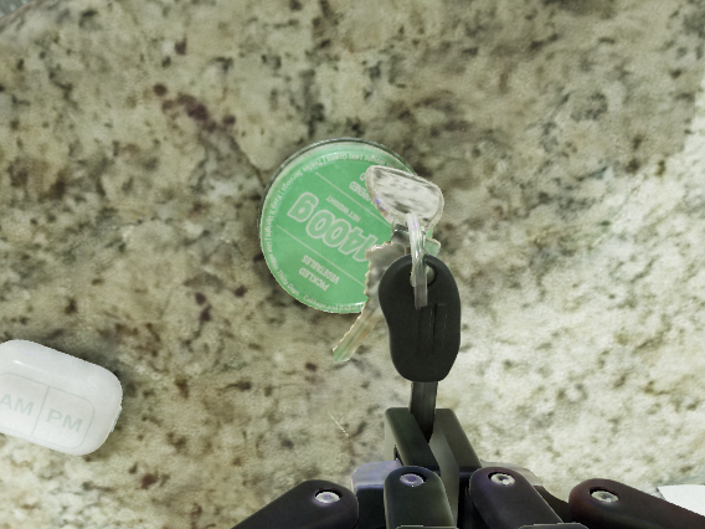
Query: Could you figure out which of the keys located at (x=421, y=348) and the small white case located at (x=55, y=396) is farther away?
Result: small white case
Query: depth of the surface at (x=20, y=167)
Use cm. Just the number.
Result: 23.2
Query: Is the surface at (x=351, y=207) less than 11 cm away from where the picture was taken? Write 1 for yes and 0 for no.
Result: 0
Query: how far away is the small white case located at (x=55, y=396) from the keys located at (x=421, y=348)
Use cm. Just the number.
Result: 17.6
